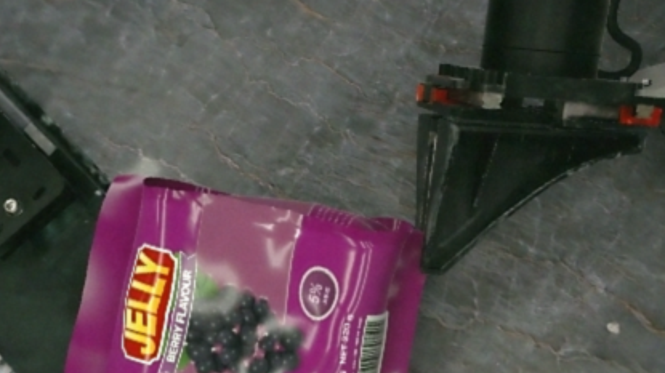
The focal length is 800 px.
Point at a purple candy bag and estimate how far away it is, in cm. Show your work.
Pixel: (241, 317)
Endpoints: (83, 291), (410, 355)
Size in the image = sqrt((410 - 83)^2 + (355 - 291)^2) = 333 px
Real size ≈ 18.6 cm
Depth = focal length * real size / size in the image = 800 * 18.6 / 333 = 44.7 cm
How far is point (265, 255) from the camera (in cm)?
40.0
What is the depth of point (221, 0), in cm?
57.1
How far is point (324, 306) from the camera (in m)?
0.39
